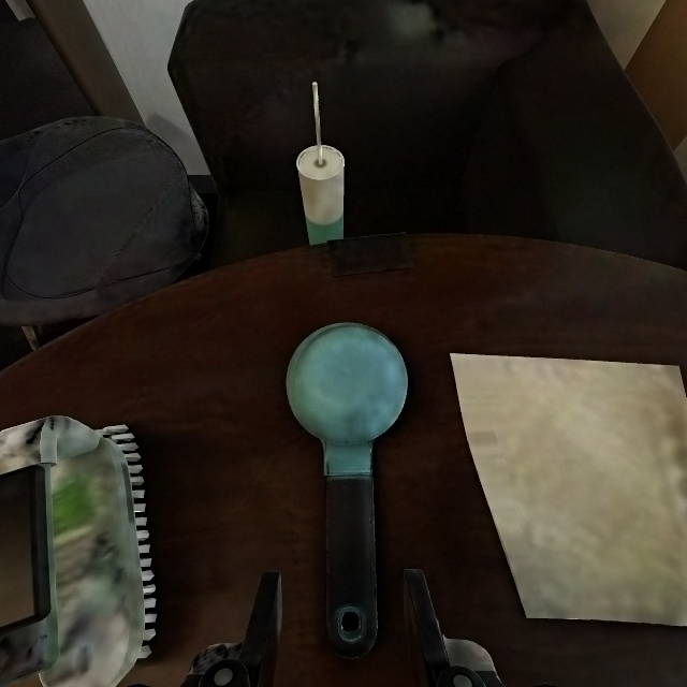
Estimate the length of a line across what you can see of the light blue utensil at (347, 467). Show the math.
Physical size ~ 13.9 cm
Opposite edges: (347, 323), (347, 658)
Size in pixels = 658 - 323 = 335 px
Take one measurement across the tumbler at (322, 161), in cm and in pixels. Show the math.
Physical size ~ 8.9 cm
Opposite edges: (297, 166), (343, 158)
Size in pixels = sqrt((343 - 297)**2 + (166 - 158)**2) = 47 px
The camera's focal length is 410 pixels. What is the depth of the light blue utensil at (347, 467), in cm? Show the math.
Distance from the camera = focal length * physical size / size in pixels = 410 * 13.9 / 335 = 17.0 cm
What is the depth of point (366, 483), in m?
0.194
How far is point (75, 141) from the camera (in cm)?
117.0
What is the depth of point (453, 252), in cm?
25.9
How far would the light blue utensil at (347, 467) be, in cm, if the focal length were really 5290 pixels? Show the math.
Distance from the camera = focal length * physical size / size in pixels = 5290 * 13.9 / 335 = 219.5 cm
